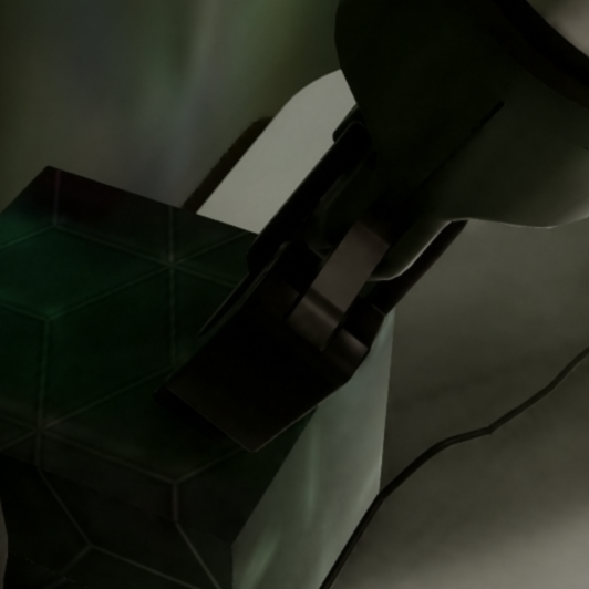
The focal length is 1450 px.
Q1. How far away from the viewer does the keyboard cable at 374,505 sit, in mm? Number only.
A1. 463

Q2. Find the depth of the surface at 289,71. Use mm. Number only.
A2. 757

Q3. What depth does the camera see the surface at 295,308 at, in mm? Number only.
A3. 292

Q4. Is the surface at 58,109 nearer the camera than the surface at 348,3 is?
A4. No

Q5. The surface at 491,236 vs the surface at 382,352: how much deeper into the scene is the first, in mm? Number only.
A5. 172

